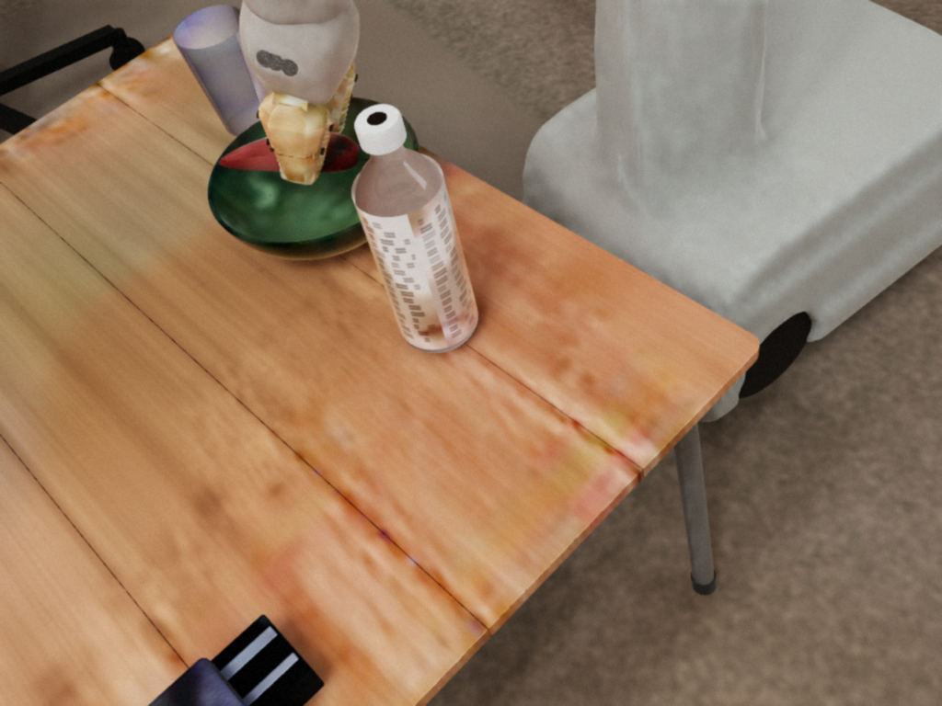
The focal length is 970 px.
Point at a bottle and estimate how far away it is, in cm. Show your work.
Location: (407, 240)
Opposite edges: (376, 263), (458, 236)
Apparent size = sqrt((458 - 376)^2 + (263 - 236)^2) = 86 px
Real size ≈ 6.4 cm
Distance = focal length * real size / apparent size = 970 * 6.4 / 86 = 72.2 cm
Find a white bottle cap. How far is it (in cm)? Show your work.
Location: (376, 130)
Opposite edges: (372, 105), (388, 153)
Apparent size = sqrt((388 - 372)^2 + (153 - 105)^2) = 51 px
Real size ≈ 3.5 cm
Distance = focal length * real size / apparent size = 970 * 3.5 / 51 = 66.6 cm
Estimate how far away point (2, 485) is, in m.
0.773
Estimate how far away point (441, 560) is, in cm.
66.8
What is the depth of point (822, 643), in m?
1.033
